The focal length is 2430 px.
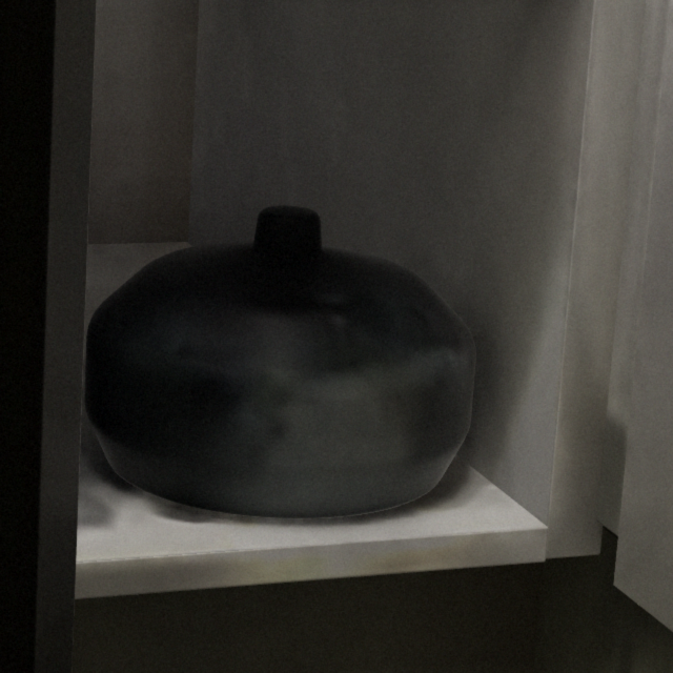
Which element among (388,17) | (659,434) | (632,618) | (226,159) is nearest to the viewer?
(659,434)

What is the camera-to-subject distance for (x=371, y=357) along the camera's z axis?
1194mm

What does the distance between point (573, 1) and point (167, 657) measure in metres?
0.404

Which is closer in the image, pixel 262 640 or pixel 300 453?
pixel 300 453

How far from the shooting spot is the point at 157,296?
4.016 ft

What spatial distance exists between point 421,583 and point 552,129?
0.274 m

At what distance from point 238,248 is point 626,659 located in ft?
0.960

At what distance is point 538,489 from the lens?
123.5cm

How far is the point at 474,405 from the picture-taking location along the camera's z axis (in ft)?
4.284

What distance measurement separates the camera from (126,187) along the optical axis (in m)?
1.747

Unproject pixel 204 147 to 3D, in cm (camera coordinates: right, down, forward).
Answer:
(-9.4, -13.4, 172.9)

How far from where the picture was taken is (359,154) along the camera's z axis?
1.450m

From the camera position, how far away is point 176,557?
1.156 m

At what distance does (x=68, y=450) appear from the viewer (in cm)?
79.0

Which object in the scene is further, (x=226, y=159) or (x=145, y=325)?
(x=226, y=159)

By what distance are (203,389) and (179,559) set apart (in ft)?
0.280

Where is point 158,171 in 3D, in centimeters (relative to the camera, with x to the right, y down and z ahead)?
(-12.9, -11.9, 175.3)
